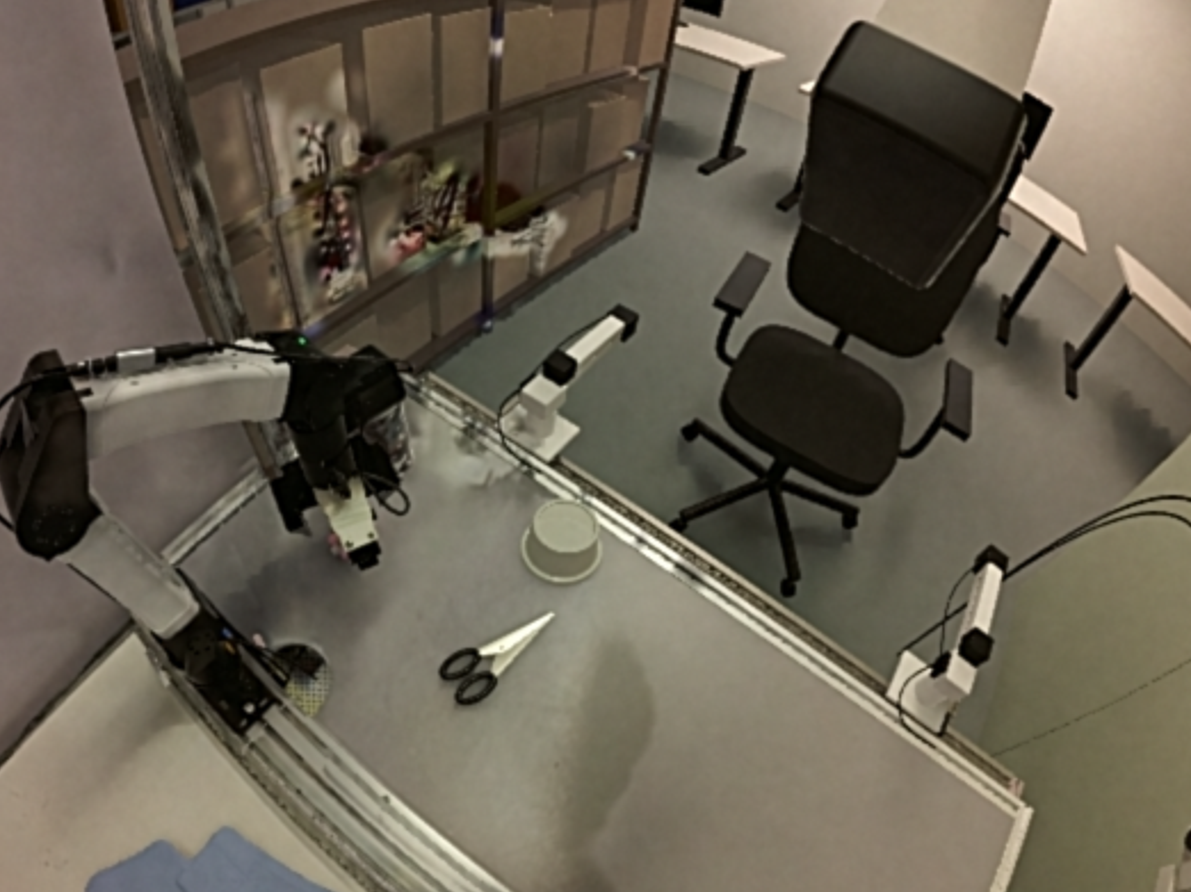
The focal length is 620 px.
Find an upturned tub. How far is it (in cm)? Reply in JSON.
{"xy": [555, 560], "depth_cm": 74.2}
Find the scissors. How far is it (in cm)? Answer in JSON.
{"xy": [503, 658], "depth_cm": 71.8}
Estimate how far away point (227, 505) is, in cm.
81.2
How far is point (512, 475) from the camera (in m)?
0.866
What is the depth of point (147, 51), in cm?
34.1
